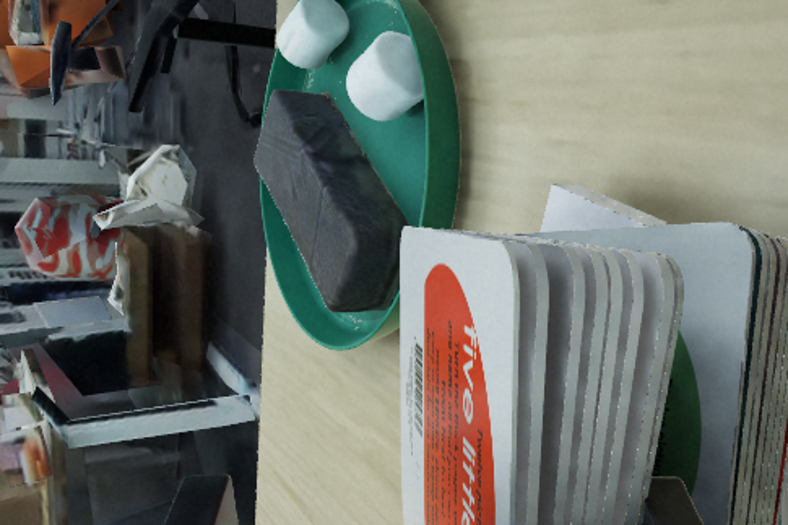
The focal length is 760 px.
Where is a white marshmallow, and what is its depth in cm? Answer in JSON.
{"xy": [303, 43], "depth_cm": 38.0}
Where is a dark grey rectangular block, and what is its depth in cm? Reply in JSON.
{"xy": [322, 168], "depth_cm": 36.1}
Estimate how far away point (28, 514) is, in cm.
172.0
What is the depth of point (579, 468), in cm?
11.2
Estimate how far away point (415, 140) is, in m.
0.341
